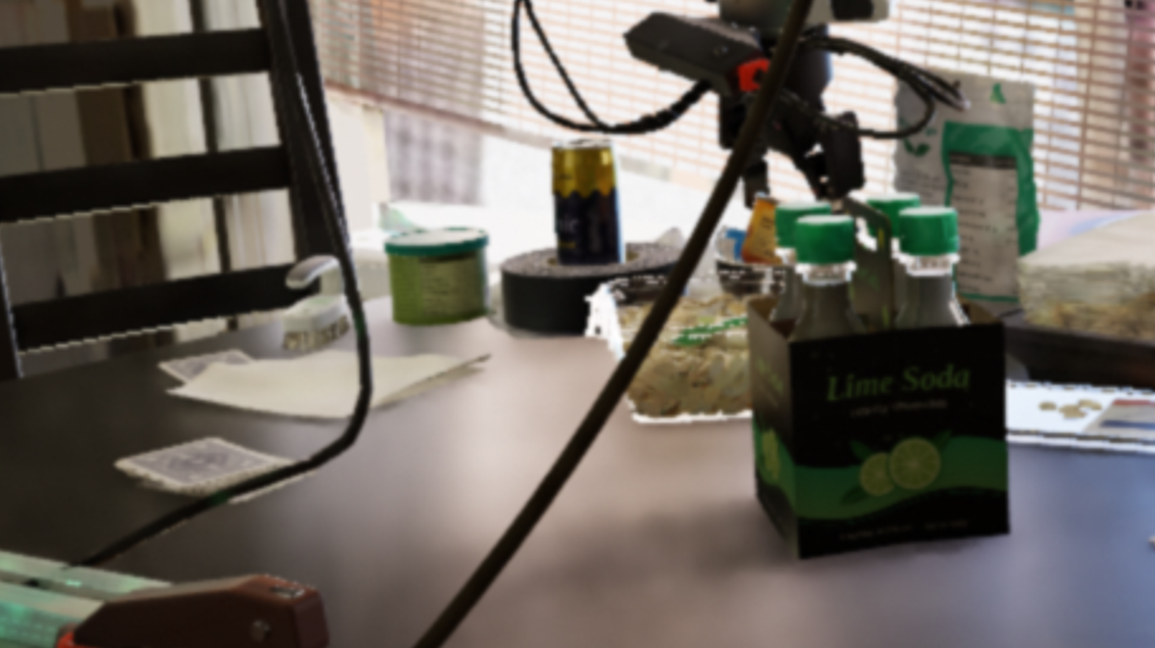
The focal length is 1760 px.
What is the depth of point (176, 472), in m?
1.037
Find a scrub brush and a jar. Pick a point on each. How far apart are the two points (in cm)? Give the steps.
Scrub brush: pixel (317, 320), depth ≈ 140.4 cm
Jar: pixel (444, 294), depth ≈ 147.1 cm
Gap in the image plane ≈ 8.9 cm
Depth gap = 147.1 - 140.4 = 6.7 cm
Straight-line distance = √(gap in the image plane² + depth gap²) = √(8.9² + 6.7²) = 11.1 cm
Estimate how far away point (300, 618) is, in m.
0.516
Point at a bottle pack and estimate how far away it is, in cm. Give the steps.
Pixel: (910, 456)
Edges: (869, 205), (887, 546)
Size in the image = √((887 - 869)² + (546 - 205)²) = 341 px
Real size ≈ 17.2 cm
Depth = focal length × real size / size in the image = 1760 × 17.2 / 341 = 88.8 cm
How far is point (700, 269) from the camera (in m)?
1.616
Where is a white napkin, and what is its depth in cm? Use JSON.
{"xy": [295, 380], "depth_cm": 127.2}
